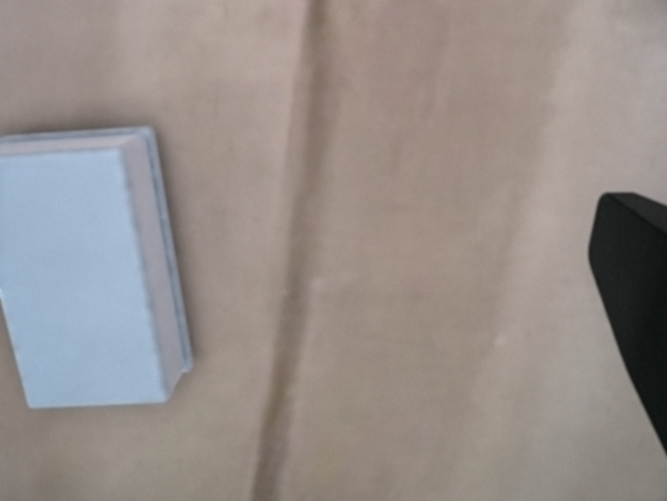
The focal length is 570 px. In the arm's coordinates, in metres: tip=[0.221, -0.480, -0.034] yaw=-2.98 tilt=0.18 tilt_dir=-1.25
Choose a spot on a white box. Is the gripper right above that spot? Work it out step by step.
White box: pixel (89, 192)
Where the gripper would land: (310, 143)
Error right in the picture ≈ -0.040 m
Error up in the picture ≈ -0.006 m
Picture right, in the arm's axes = (cos(yaw), sin(yaw)) = (cos(-2.98), sin(-2.98)) = (-0.987, -0.161)
Picture up, in the arm's axes = (-sin(yaw), cos(yaw)) = (0.161, -0.987)
Move = error right × picture right + error up × picture up = -0.040 × (-0.987, -0.161) + (-0.006) × (0.161, -0.987) = (0.039, 0.012) m
New position = tip + move = (0.221, -0.480) + (0.039, 0.012) = (0.260, -0.468) m
Distance to move = √(0.039² + 0.012²) = 0.041 m
Lined up (within 0.02 m)? 0.041 ≥ 0.02, so no
